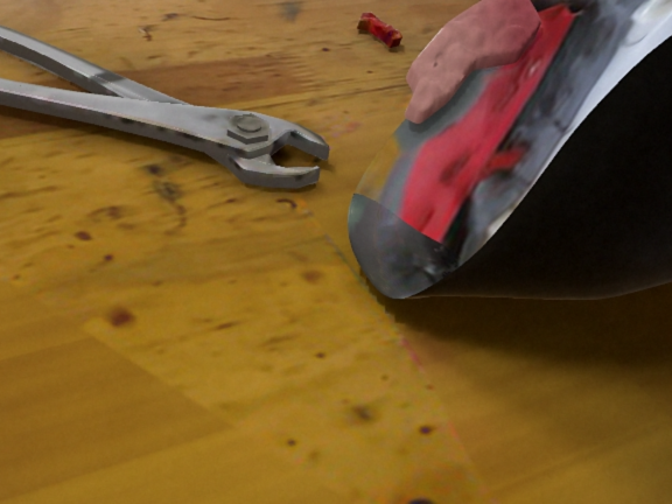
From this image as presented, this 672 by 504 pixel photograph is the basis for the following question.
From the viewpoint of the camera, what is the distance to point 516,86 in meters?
0.320

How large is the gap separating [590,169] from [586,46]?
0.360 ft

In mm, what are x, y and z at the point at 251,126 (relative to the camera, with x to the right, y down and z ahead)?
(-28, -41, 333)

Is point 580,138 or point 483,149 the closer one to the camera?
point 580,138

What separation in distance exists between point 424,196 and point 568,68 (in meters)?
0.064

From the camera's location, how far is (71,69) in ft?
1.172

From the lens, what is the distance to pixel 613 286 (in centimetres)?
26.5

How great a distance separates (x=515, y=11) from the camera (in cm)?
32.8

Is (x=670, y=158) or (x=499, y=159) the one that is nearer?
(x=670, y=158)

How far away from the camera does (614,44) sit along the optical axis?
0.318m

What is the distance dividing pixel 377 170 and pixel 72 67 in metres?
0.120

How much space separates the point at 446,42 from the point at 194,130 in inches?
3.40

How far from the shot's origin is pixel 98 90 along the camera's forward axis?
0.354 meters

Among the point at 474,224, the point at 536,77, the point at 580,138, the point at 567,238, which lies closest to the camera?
the point at 580,138

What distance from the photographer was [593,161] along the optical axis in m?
0.225

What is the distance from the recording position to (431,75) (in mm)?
319

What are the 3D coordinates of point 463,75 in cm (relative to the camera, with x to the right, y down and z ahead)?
(4.0, -5.6, 31.9)
